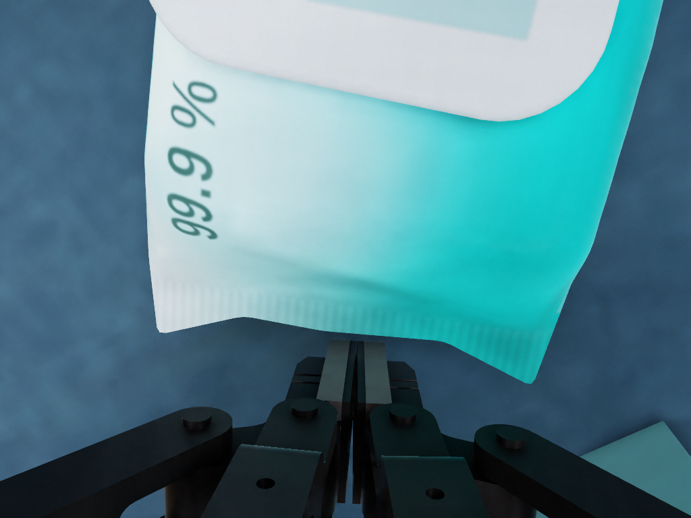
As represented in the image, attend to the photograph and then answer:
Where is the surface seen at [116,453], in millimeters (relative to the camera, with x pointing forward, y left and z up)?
(96, 35, -30)

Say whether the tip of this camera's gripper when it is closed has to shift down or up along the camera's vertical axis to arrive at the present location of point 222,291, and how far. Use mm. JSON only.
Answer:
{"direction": "up", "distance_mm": 24}

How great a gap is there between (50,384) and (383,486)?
16.0cm

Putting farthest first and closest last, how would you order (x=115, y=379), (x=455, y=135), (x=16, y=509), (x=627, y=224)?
1. (x=115, y=379)
2. (x=627, y=224)
3. (x=455, y=135)
4. (x=16, y=509)

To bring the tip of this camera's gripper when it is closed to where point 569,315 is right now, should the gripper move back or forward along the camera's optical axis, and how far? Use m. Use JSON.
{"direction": "forward", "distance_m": 0.041}

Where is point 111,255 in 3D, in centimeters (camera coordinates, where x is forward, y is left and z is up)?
(19.5, 7.4, 0.1)

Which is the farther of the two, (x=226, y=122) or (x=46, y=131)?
(x=46, y=131)

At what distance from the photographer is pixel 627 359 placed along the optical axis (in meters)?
0.20

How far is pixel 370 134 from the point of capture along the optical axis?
0.10 meters

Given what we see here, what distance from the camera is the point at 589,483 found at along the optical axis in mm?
94

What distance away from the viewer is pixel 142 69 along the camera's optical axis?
0.18 metres

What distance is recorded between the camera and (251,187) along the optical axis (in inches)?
4.24

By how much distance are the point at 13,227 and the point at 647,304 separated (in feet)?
0.65

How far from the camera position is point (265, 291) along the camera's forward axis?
0.14 meters

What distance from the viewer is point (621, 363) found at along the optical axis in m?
0.20

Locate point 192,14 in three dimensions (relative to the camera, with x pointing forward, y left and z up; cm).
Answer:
(9.7, 2.4, 3.8)

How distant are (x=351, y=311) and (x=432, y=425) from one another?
3.8 centimetres

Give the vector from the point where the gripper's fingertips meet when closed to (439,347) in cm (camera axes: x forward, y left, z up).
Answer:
(4.6, -2.8, 0.3)

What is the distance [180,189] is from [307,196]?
24 mm

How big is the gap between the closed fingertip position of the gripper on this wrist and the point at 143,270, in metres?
0.08

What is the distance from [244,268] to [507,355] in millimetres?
62

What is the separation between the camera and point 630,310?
19.1 centimetres

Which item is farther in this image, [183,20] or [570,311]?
[570,311]

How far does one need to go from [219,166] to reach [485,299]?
6.0cm

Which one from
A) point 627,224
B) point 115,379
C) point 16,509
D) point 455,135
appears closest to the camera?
point 16,509

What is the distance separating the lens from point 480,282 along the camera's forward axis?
12.0 centimetres

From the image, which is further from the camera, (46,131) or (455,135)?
(46,131)
